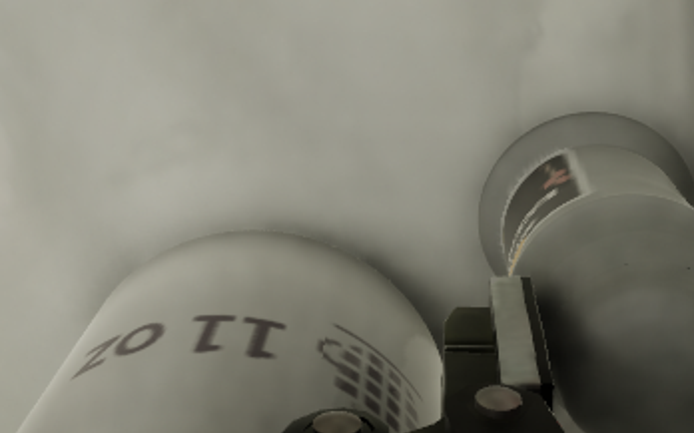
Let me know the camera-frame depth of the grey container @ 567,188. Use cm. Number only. 18
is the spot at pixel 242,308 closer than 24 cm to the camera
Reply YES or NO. YES
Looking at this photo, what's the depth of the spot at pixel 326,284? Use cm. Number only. 20
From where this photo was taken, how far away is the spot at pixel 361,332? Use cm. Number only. 19
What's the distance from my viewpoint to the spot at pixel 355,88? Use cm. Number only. 21
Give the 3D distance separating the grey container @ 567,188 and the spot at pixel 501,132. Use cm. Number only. 3
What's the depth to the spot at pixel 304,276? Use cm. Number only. 20
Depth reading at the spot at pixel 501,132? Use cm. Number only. 21
